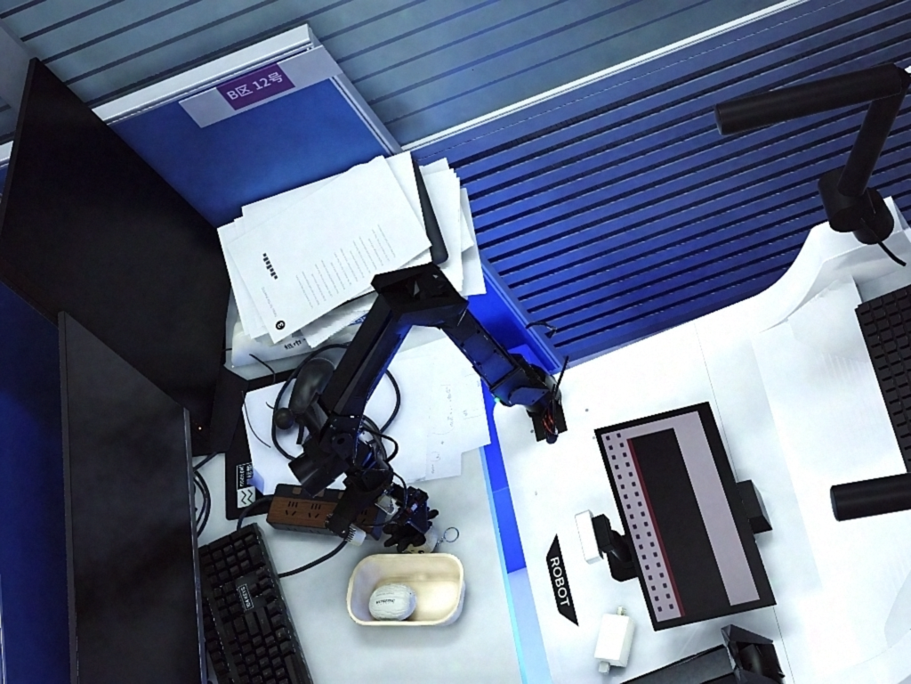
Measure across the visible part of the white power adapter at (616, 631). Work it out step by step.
Physical span ≈ 10.0 cm
Endpoints: (607, 674), (622, 606)
Span in pixels = √((622 - 607)² + (674 - 606)²) = 70 px
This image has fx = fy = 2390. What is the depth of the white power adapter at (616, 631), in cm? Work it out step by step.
Depth = focal length · physical span / span in pixels = 2390 · 10.0 / 70 = 341.4 cm
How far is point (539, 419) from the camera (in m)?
3.67
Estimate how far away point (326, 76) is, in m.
3.68
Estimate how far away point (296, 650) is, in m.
3.64
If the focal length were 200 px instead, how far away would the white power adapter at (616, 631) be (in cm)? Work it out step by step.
Depth = focal length · physical span / span in pixels = 200 · 10.0 / 70 = 28.6 cm
